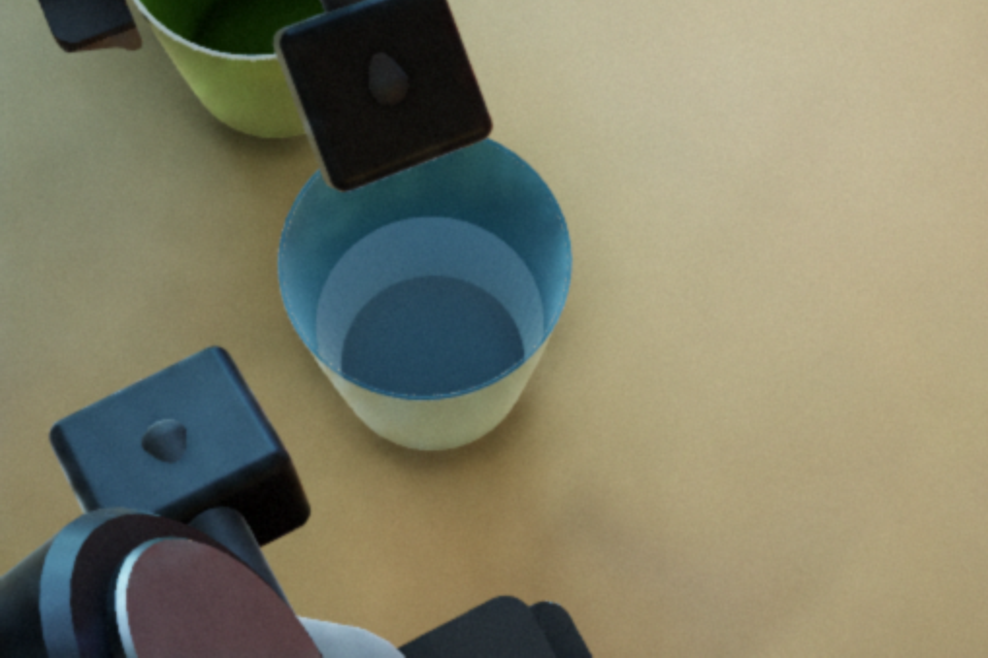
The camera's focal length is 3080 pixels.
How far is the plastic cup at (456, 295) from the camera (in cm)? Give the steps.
Physical size ≈ 7.8 cm
Edges: (293, 326), (572, 274)
Size in pixels = sqrt((572 - 293)^2 + (326 - 274)^2) = 284 px
Depth = focal length * physical size / size in pixels = 3080 * 7.8 / 284 = 84.6 cm
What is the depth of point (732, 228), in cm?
91.5
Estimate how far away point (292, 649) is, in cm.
46.7
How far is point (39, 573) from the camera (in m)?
0.442
